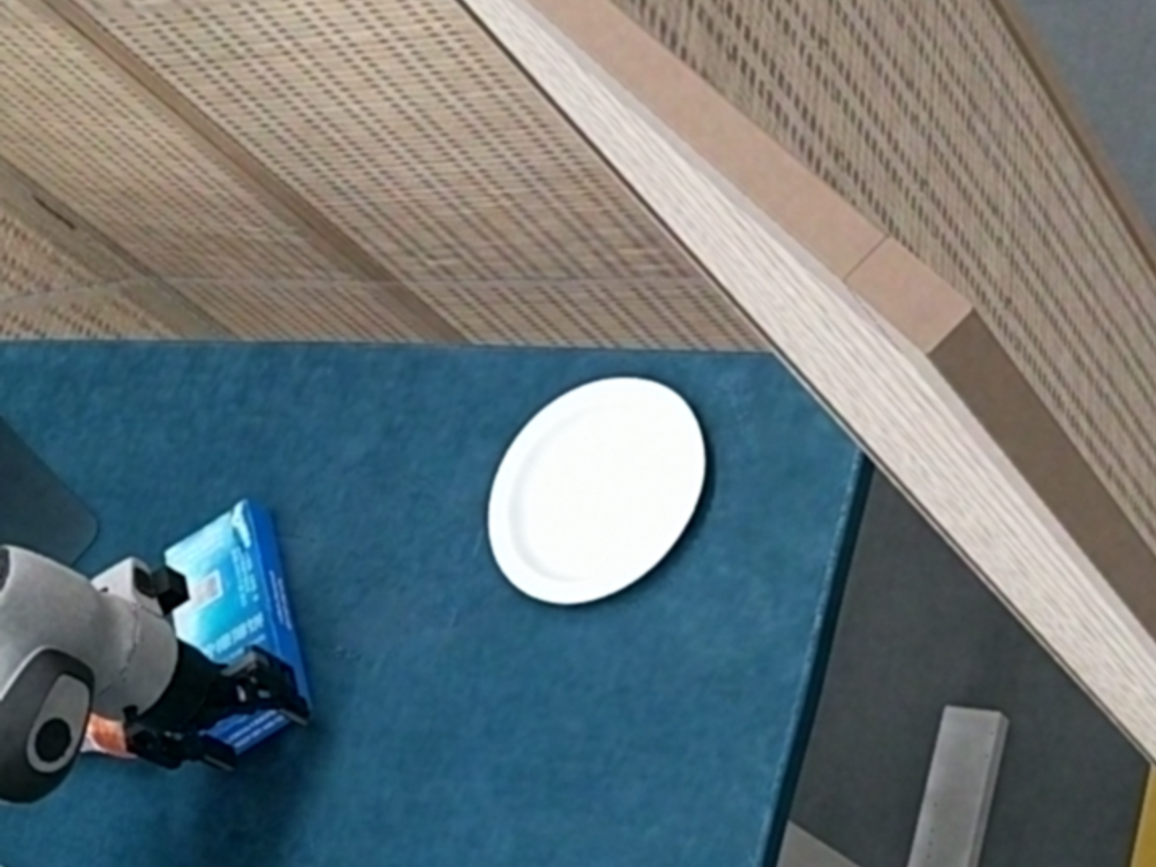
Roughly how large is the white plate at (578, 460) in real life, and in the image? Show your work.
Physical size ≈ 20.6 cm
Edge pixels: (508, 577), (683, 402)
Apparent size = √((683 - 508)² + (577 - 402)²) = 247 px
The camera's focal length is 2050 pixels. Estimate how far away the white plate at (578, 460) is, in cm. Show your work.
Depth = focal length · physical size / apparent size = 2050 · 20.6 / 247 = 171.0 cm
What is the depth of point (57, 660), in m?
1.48
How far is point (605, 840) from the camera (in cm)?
157.2
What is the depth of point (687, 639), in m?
1.62
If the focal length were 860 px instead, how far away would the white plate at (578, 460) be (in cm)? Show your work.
Depth = focal length · physical size / apparent size = 860 · 20.6 / 247 = 71.7 cm
